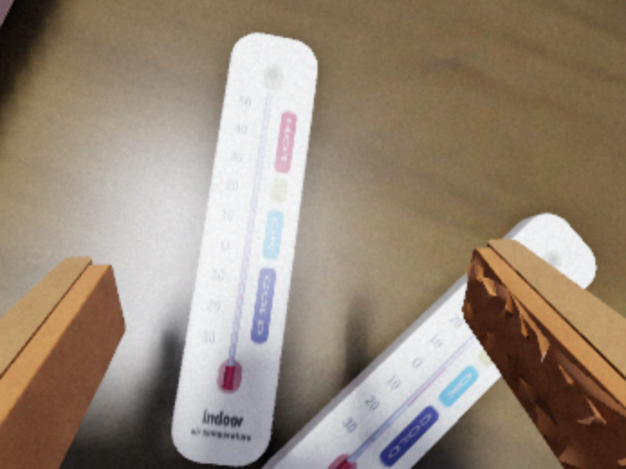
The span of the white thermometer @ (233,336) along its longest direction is 5.6 in.
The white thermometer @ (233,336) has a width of 1.2 in.
